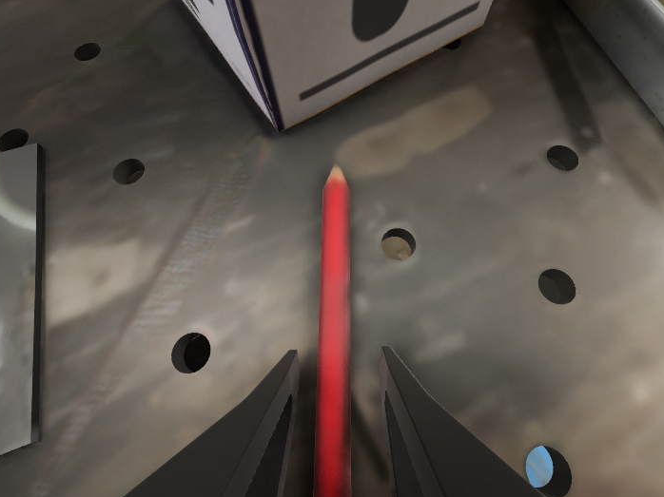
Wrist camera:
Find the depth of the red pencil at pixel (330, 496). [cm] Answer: 9.7 cm.
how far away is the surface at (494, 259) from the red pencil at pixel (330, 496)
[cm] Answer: 11.2 cm.
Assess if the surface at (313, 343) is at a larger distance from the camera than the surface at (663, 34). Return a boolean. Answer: False
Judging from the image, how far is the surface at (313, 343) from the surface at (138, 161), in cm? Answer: 13.3 cm.
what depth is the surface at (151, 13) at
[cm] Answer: 19.9 cm.
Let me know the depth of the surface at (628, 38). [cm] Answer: 16.1 cm.
